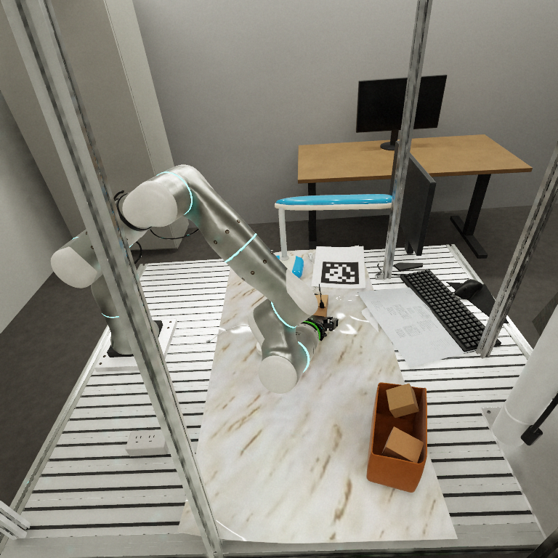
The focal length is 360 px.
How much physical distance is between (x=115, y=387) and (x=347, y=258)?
1061 millimetres

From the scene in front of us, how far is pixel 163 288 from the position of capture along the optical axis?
61.13 inches

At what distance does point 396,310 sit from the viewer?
130.9cm

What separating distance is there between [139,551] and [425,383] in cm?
85.5

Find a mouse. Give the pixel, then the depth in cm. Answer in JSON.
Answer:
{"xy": [463, 290], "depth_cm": 135.6}

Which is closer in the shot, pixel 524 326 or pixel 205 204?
pixel 205 204

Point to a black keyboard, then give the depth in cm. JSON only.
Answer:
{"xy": [441, 302], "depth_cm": 132.1}

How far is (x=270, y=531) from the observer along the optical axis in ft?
2.604

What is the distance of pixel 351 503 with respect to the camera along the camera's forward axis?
0.828 metres

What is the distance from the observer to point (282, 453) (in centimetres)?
93.5

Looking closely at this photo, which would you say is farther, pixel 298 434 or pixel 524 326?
pixel 524 326

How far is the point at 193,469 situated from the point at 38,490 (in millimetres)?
589

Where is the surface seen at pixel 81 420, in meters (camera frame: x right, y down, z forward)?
(-0.592, 0.422, 1.062)

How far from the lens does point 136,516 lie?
2.766 feet

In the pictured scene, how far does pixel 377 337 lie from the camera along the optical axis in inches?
48.38

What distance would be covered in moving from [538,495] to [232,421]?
2.485 ft

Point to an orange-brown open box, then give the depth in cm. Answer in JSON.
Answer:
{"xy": [402, 453], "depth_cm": 77.2}

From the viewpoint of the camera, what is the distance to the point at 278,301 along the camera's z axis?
2.780 feet

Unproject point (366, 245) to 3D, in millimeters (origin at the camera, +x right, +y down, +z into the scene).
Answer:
(743, -281, 3016)

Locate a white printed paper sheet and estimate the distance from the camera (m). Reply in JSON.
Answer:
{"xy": [416, 326], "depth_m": 1.244}

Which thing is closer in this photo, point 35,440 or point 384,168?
point 35,440
